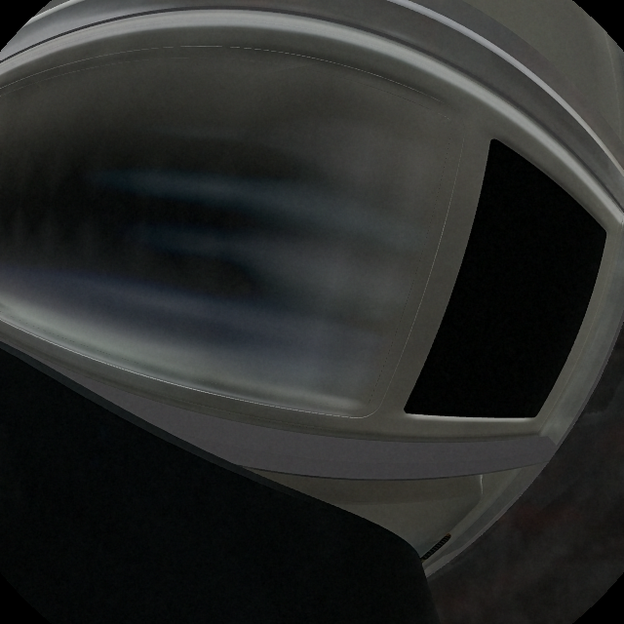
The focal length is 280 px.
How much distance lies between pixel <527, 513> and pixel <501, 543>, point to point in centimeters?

I'd say 3.9cm.

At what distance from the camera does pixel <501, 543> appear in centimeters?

Somewhere near 13.7cm.

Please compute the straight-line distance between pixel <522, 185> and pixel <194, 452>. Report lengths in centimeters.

18.8cm

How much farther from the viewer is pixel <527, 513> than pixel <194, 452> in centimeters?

Roughly 3.1cm.

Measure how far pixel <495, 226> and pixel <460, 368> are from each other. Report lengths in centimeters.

~6.9cm

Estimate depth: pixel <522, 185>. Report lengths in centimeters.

9.6cm.

